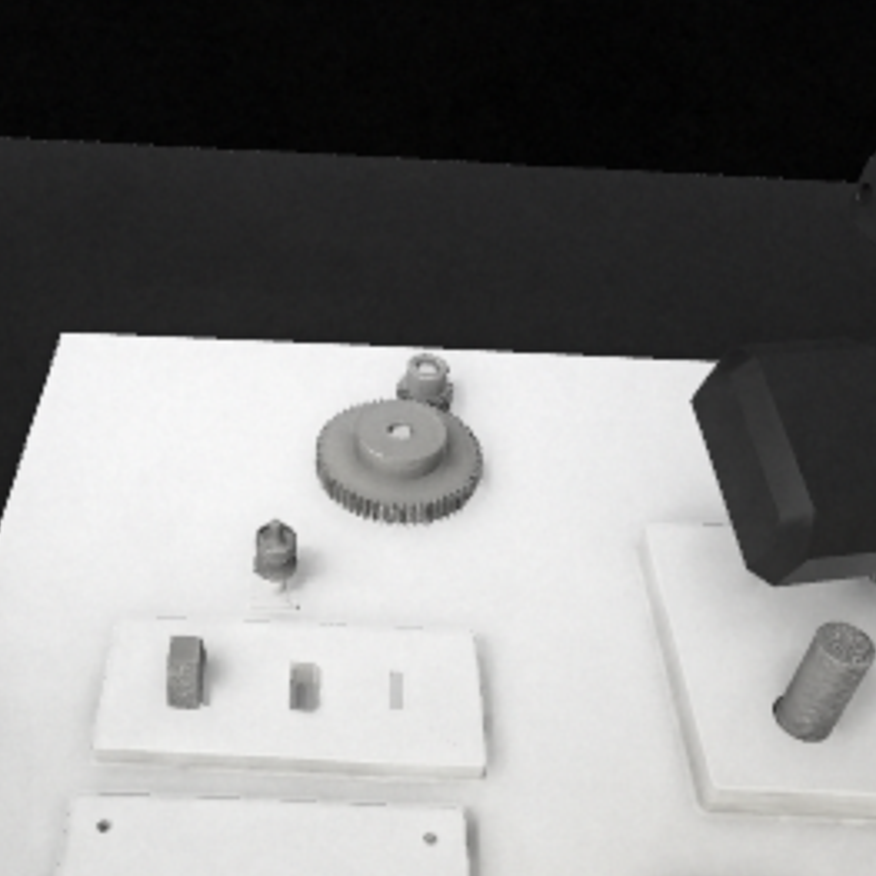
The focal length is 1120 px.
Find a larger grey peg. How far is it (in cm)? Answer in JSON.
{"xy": [804, 694], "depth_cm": 32.4}
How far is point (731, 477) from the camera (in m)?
0.292
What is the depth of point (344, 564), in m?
0.395
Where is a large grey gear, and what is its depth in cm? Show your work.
Location: (414, 484)
Edges: (317, 461), (482, 461)
Size in pixels = 482 - 317 = 165 px
Real size: about 6.2 cm
Depth = focal length * real size / size in pixels = 1120 * 6.2 / 165 = 42.1 cm
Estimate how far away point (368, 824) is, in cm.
31.3
